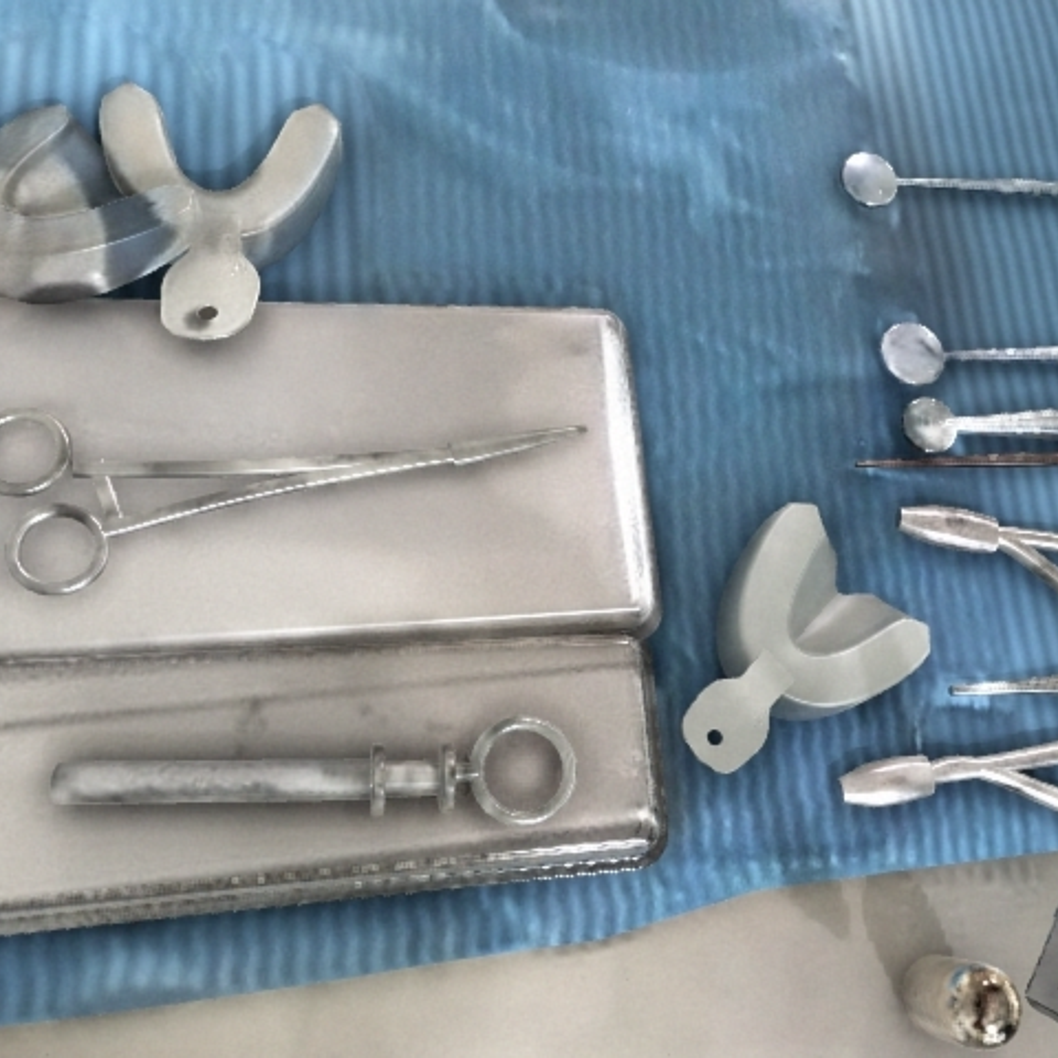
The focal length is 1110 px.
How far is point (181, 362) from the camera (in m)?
0.308
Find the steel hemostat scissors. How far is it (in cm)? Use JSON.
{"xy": [325, 468], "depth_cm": 30.8}
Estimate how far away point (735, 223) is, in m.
0.384
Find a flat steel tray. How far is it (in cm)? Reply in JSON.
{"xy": [516, 373], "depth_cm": 33.4}
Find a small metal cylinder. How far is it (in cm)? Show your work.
Pixel: (988, 1019)
Opposite edges: (901, 987), (1022, 1017)
Span in pixels = sqrt((1022 - 901)^2 + (1017 - 987)^2) = 125 px
Physical span ≈ 3.6 cm
Depth = focal length * physical span / span in pixels = 1110 * 3.6 / 125 = 32.0 cm
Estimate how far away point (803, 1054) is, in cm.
31.7
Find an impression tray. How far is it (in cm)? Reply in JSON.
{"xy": [45, 212], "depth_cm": 31.2}
